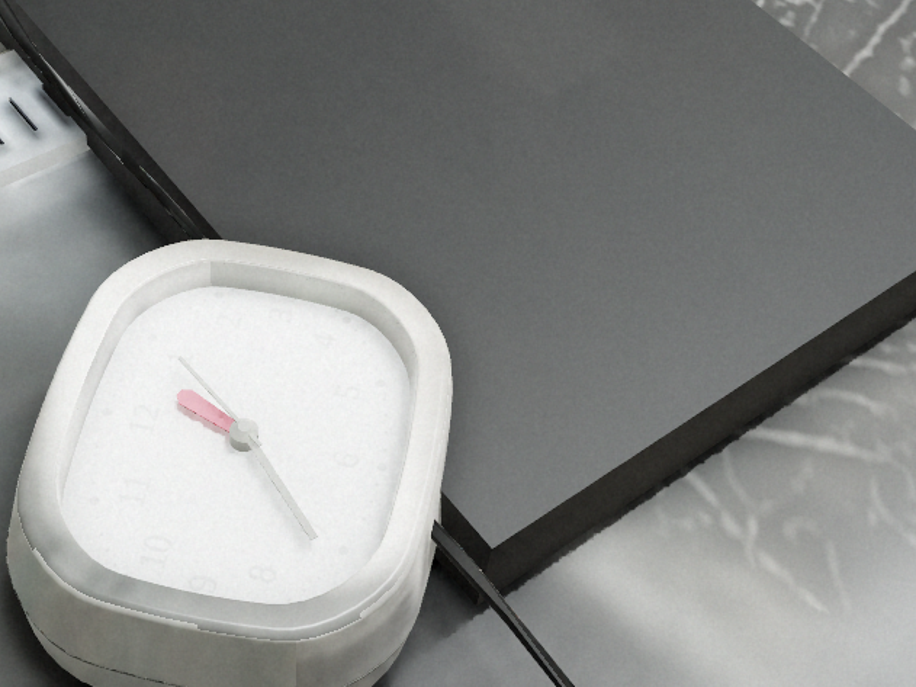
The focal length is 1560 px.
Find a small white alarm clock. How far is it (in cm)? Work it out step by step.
Pixel: (269, 465)
Edges: (26, 451), (439, 489)
Size in pixels = √((439 − 26)² + (489 − 451)²) = 415 px
Real size ≈ 9.1 cm
Distance = focal length × real size / size in pixels = 1560 × 9.1 / 415 = 34.2 cm
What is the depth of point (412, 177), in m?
0.424
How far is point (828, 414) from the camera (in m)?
0.422
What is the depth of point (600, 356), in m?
0.390
